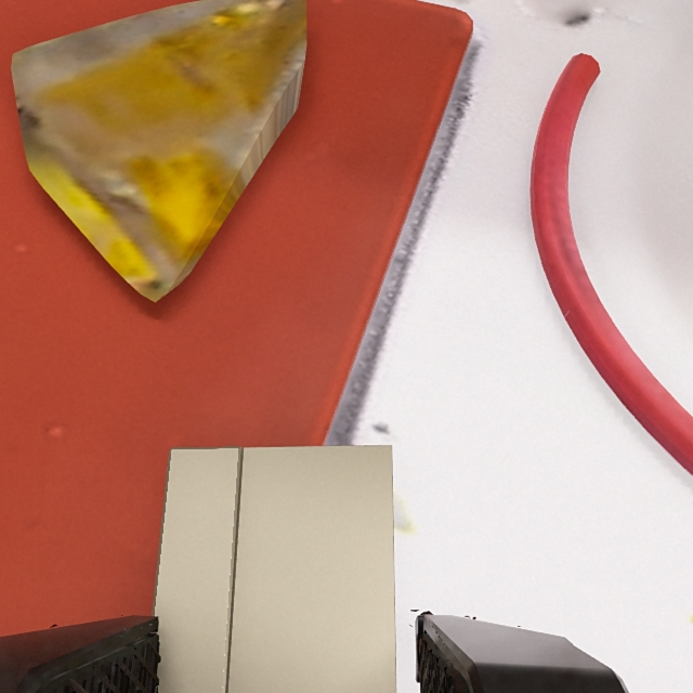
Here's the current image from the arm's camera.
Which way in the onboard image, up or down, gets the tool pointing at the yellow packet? up
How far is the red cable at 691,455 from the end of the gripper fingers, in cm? approximately 6.1 cm
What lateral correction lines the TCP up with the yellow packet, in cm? left: 1.9 cm
